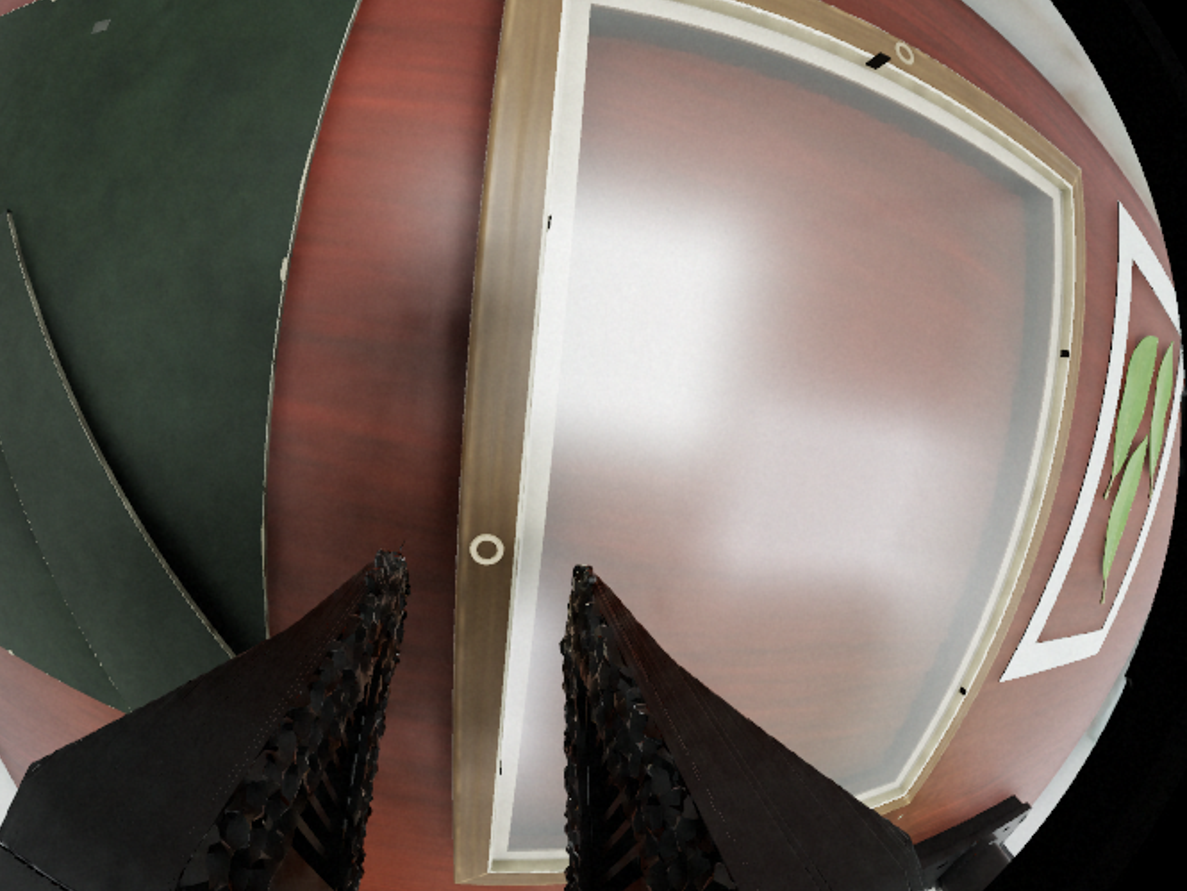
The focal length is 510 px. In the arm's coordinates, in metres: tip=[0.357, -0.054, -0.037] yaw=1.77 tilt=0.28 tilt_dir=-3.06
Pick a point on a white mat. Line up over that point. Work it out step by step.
White mat: at (1030, 657)
Going straight down, the gripper lands at: (487, 548)
Offset right in the picture ≈ 0.325 m
Offset up in the picture ≈ -0.088 m
Picture right, in the arm's axes = (cos(yaw), sin(yaw)) = (cos(1.77), sin(1.77)) = (-0.198, 0.980)
Picture up, in the arm's axes = (-sin(yaw), cos(yaw)) = (-0.980, -0.198)
Move = offset right × picture right + offset up × picture up = 0.325 × (-0.198, 0.980) + (-0.088) × (-0.980, -0.198) = (0.022, 0.336) m
Goal = tip + move = (0.357, -0.054) + (0.022, 0.336) = (0.379, 0.282) m
Distance to move = √(0.022² + 0.336²) = 0.337 m
Lined up to begin with (within 0.02 m)? 0.337 ≥ 0.02, so no
